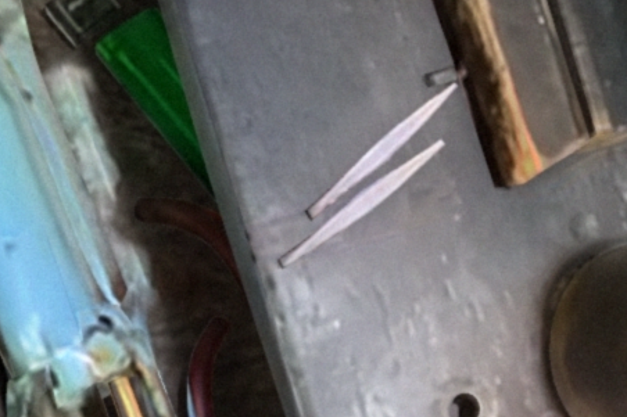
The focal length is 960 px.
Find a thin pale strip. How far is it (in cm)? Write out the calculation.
Position in the image: (390, 180)
Endpoints: (281, 268), (442, 139)
Size in pixels = √((442 − 281)² + (268 − 139)²) = 206 px
Real size ≈ 5.1 cm
Distance from the camera = focal length × real size / size in pixels = 960 × 5.1 / 206 = 23.8 cm
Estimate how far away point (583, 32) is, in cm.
22.9
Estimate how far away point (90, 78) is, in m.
0.288
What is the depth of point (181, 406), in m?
0.289
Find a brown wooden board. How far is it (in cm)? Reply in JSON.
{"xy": [495, 43], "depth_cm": 22.5}
